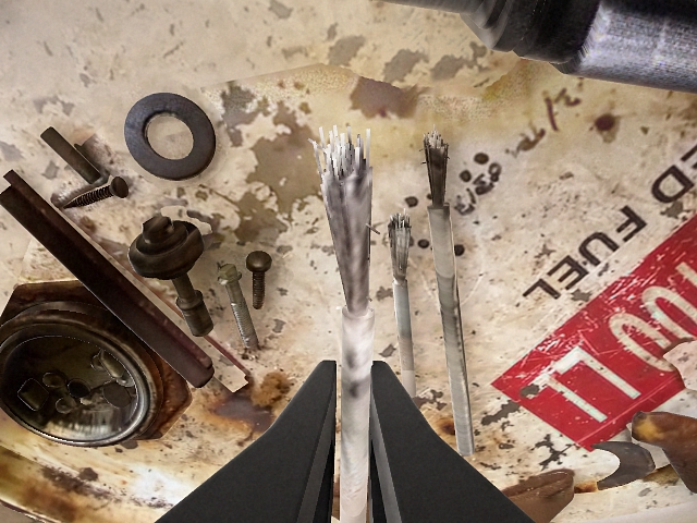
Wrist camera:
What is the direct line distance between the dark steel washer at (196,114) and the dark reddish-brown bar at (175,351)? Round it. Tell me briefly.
9cm
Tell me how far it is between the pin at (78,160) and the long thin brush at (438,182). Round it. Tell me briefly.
Around 12cm, point to point.
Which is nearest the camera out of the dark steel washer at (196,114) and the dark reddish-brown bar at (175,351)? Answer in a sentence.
The dark steel washer is in front.
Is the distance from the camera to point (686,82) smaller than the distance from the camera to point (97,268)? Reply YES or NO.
YES.
